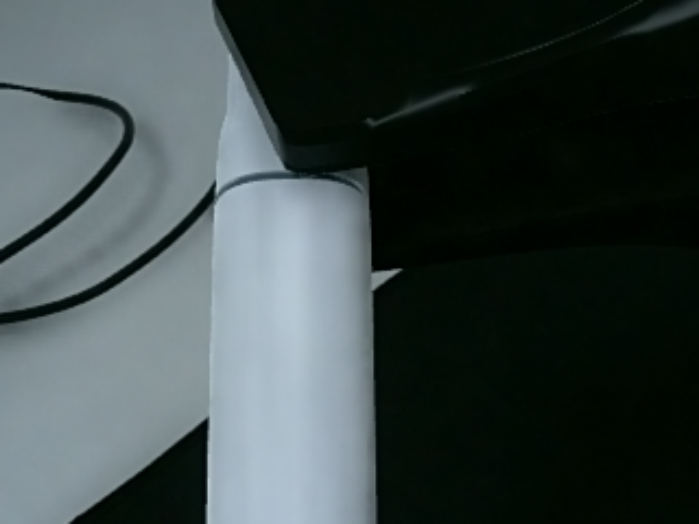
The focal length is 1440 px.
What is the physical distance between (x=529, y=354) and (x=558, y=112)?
7.57 inches

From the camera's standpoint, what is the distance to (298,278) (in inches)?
5.32

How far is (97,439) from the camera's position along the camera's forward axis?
314 mm

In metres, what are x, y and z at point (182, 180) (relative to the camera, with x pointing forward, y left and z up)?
(0.368, 0.043, 0.021)

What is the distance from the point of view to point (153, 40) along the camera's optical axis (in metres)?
0.41

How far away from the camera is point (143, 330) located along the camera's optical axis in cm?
33.5

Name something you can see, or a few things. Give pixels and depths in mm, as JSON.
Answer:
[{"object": "white pen", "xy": [304, 457], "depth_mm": 127}]

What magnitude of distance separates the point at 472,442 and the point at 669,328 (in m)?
0.06

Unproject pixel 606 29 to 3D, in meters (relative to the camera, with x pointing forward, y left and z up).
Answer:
(0.133, -0.023, 0.021)

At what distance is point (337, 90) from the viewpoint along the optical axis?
0.14 m

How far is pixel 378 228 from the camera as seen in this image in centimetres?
15.6

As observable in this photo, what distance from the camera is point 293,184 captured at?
0.459 feet

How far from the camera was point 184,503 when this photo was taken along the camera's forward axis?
29.8 centimetres
